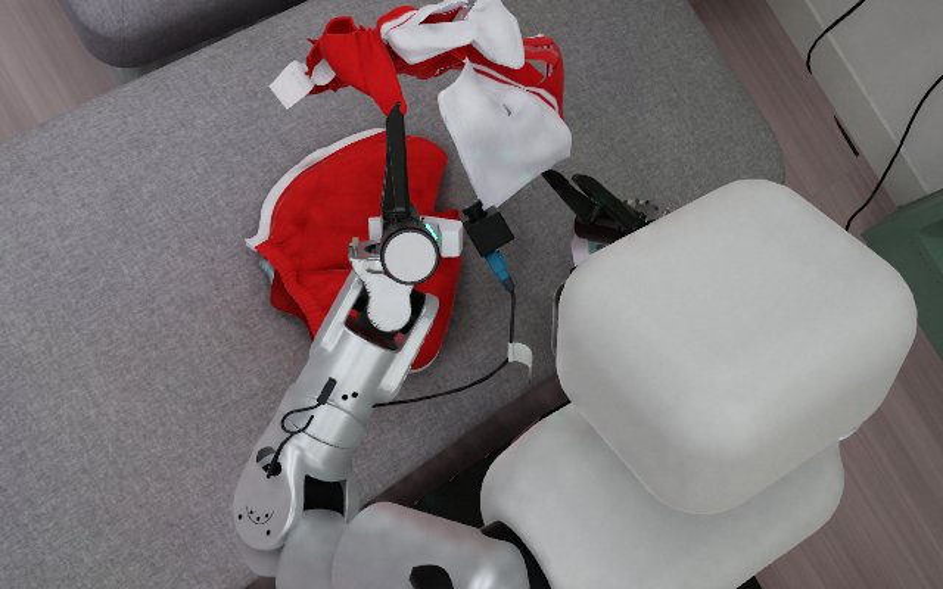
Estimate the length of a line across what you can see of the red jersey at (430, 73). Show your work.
Real span ~ 24.0 cm
Edges: (330, 21), (571, 146)
Apparent span = sqrt((571 - 330)**2 + (146 - 21)**2) = 271 px
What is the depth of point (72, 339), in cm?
98.2
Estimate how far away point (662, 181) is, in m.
1.228
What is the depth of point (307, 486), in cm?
75.2
